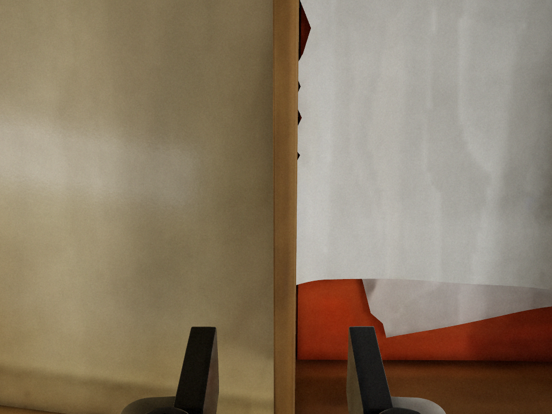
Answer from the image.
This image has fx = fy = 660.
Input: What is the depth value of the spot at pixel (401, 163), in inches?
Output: 9.7 in.
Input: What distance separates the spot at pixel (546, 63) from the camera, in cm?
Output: 23.4 cm.
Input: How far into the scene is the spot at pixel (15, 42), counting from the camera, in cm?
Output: 24.3 cm.
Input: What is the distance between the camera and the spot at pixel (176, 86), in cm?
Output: 24.8 cm.
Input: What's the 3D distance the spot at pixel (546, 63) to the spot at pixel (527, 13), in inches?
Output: 0.7 in.
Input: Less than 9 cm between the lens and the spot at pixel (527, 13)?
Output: Nope.
